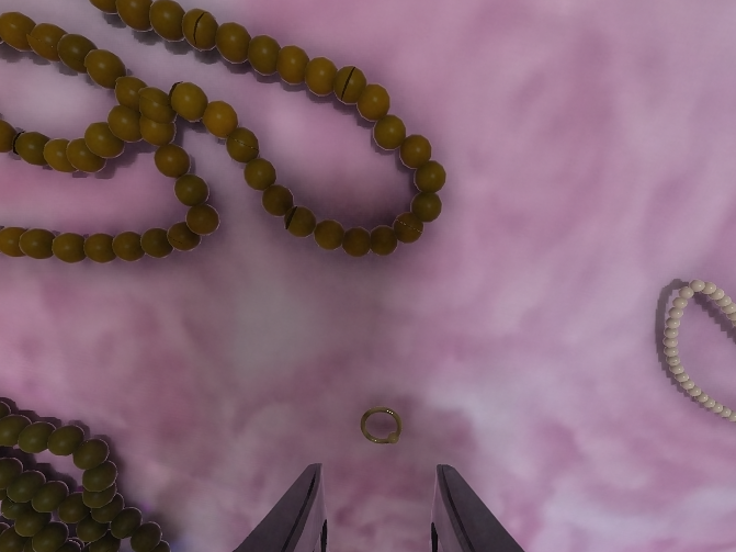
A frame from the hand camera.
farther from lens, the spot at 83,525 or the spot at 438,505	spot at 83,525
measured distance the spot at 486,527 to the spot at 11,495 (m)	0.133
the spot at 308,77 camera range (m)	0.090
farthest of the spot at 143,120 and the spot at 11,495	spot at 11,495
